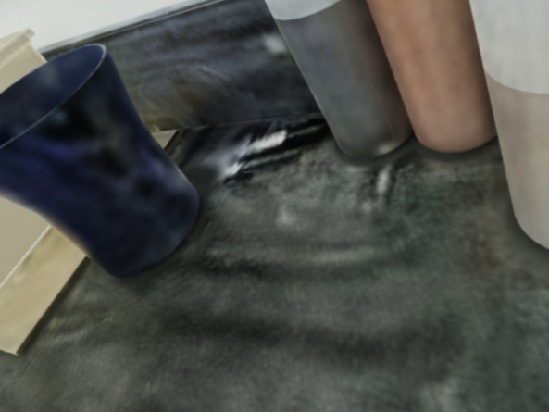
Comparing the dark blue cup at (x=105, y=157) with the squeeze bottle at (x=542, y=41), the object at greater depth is the dark blue cup.
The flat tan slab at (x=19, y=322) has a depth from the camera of 0.302 m.
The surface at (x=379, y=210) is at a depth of 0.226 m.
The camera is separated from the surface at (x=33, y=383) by 0.265 m.
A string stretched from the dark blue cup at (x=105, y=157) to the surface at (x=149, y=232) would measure 0.054 m.
